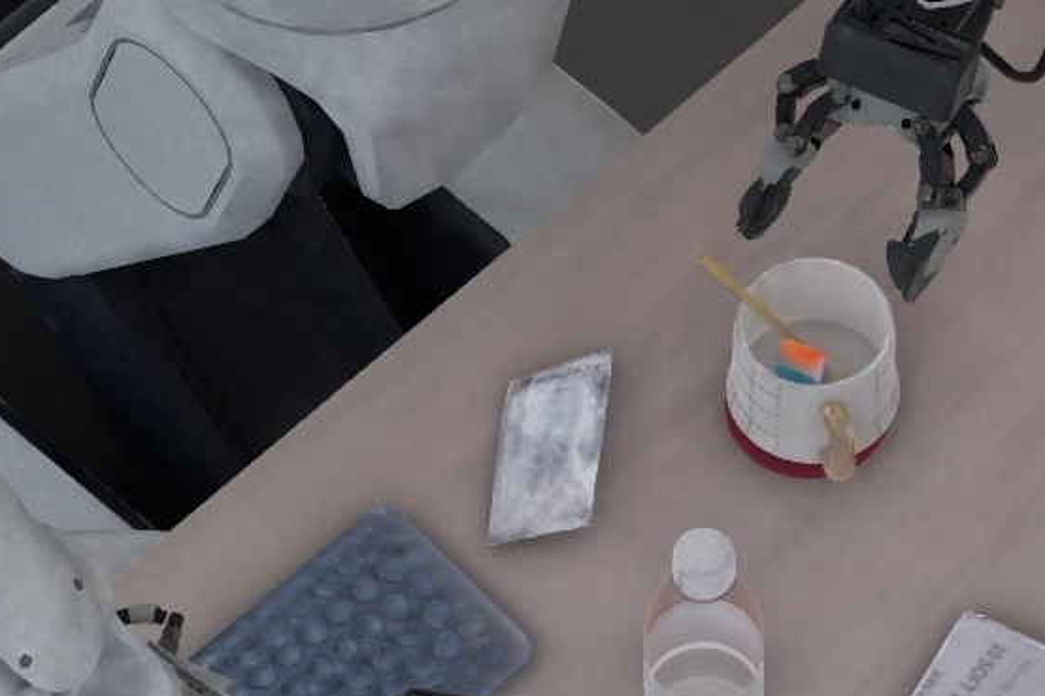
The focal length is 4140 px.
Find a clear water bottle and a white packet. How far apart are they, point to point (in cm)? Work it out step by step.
Clear water bottle: pixel (695, 638), depth ≈ 194.8 cm
White packet: pixel (981, 668), depth ≈ 206.5 cm
Difference in the image plane ≈ 14.5 cm
Depth difference = 206.5 - 194.8 = 11.7 cm
Total distance = √(difference in the image plane² + depth difference²) = √(14.5² + 11.7²) = 18.6 cm
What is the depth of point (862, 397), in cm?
208.6
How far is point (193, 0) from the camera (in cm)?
208.0
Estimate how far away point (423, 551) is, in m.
2.108
